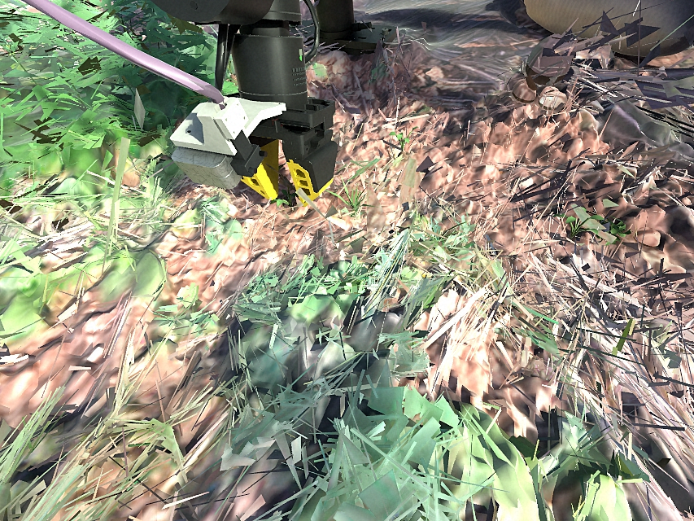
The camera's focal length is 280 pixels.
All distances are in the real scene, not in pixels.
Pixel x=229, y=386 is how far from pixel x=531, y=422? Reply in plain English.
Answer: 9 inches
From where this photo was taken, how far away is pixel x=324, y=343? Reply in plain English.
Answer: Pixel x=324, y=343 sits about 8 inches away.
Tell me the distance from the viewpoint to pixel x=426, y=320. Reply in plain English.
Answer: The depth is 9 inches.
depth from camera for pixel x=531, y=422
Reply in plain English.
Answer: Approximately 7 inches.
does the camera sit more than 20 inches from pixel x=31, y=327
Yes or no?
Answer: No
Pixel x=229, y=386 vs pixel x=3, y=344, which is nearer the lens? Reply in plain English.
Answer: Pixel x=229, y=386 sits closer.
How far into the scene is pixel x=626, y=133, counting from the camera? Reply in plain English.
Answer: Maybe 12 inches.
